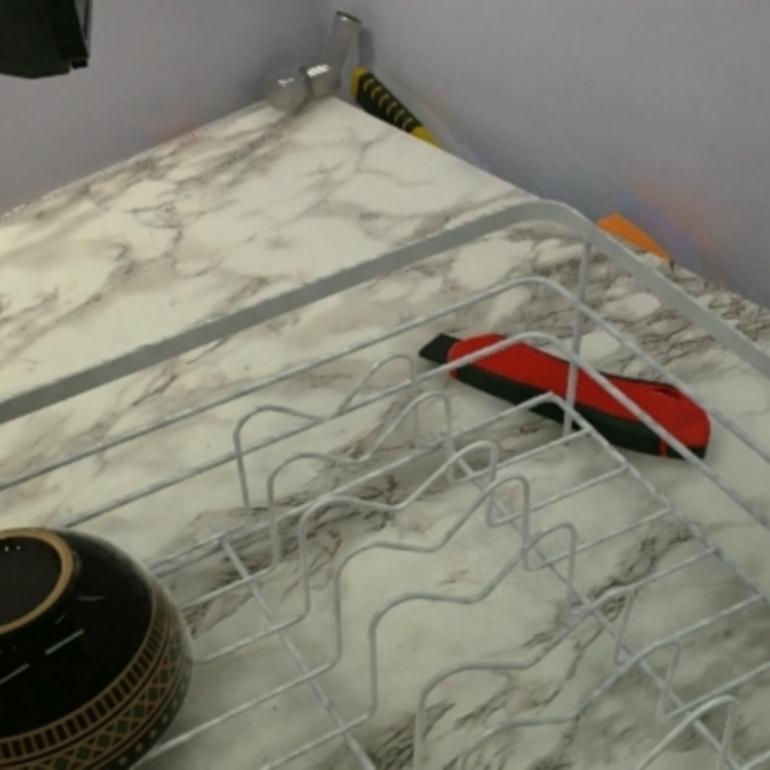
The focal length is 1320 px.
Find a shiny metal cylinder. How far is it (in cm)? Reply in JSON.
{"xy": [312, 81], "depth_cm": 94.2}
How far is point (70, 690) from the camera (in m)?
0.452
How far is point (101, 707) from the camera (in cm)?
45.8
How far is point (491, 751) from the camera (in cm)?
50.4
